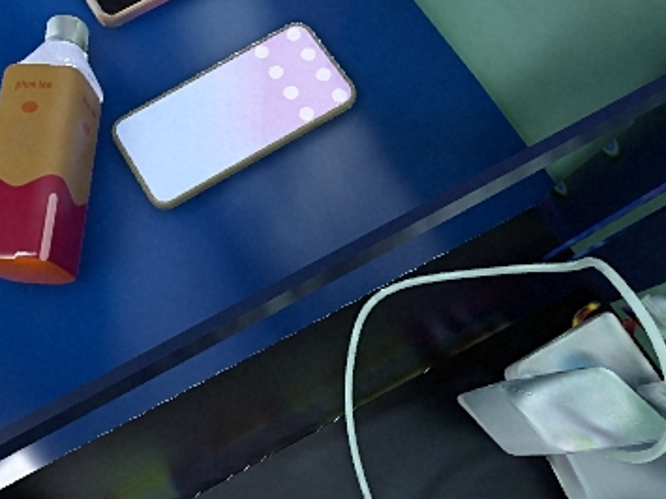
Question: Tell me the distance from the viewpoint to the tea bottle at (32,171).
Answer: Its depth is about 37.9 cm.

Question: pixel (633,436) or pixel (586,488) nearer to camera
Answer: It looks like pixel (633,436) is nearer.

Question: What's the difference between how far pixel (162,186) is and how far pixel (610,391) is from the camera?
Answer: That's about 8.9 cm.

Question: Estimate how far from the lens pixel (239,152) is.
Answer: Roughly 45.5 cm from the viewpoint.

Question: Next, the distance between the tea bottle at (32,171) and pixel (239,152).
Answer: I'd say 13.9 cm.

